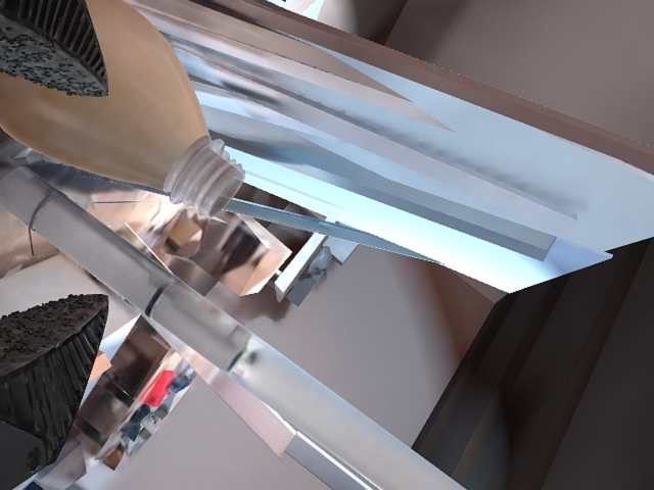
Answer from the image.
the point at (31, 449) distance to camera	14.5 cm
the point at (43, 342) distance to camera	15.5 cm
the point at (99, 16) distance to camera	30.5 cm
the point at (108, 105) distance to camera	30.2 cm
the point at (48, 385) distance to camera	15.3 cm
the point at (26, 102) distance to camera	29.8 cm
